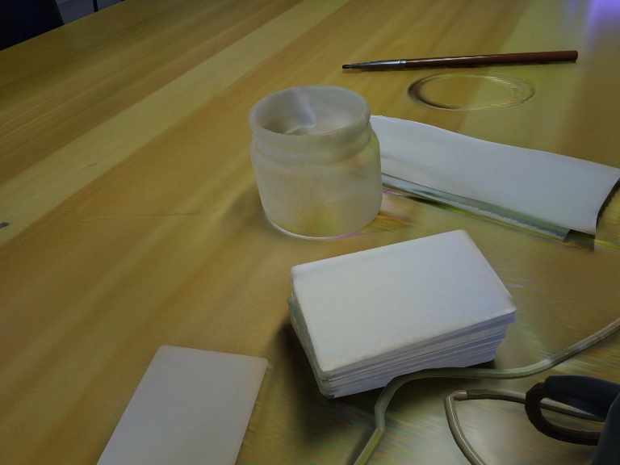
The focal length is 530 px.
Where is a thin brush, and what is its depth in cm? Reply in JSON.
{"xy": [477, 59], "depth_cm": 34.4}
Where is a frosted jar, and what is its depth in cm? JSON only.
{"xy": [317, 152], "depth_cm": 19.7}
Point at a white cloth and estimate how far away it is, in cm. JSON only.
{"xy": [472, 168], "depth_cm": 23.2}
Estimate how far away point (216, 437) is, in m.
0.148
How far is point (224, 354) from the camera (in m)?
0.171
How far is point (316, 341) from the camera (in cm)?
14.7
